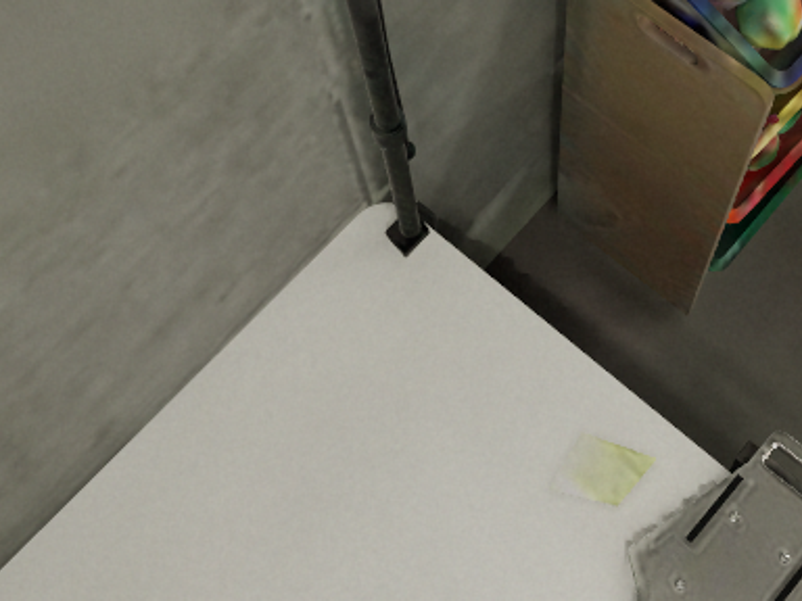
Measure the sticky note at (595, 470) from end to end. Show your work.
Actual size ≈ 8.2 cm
Edges: (566, 460), (634, 484)
Size in pixels = √((634 − 566)² + (484 − 460)²) = 72 px
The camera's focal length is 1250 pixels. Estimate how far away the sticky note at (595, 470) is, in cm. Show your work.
Depth = focal length × actual size ÷ size in pixels = 1250 × 8.2 ÷ 72 = 142.4 cm
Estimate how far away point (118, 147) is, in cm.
105.1
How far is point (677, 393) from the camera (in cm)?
211.7
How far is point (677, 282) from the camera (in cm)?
207.1
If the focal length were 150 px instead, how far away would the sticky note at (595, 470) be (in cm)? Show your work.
Depth = focal length × actual size ÷ size in pixels = 150 × 8.2 ÷ 72 = 17.1 cm
